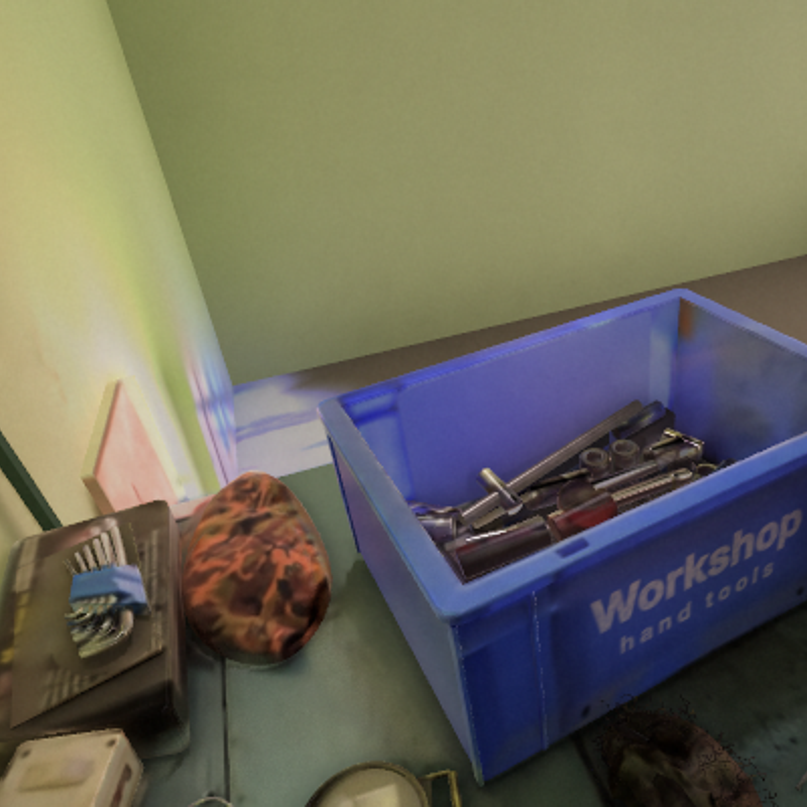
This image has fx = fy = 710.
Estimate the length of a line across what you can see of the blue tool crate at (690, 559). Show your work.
Actual size ≈ 29.6 cm
Edge pixels: (558, 327), (726, 645)
Size in the image = sqrt((726 - 558)^2 + (645 - 327)^2) = 360 px
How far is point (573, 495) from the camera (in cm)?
59.3
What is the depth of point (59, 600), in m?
0.575
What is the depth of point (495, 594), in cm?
38.4
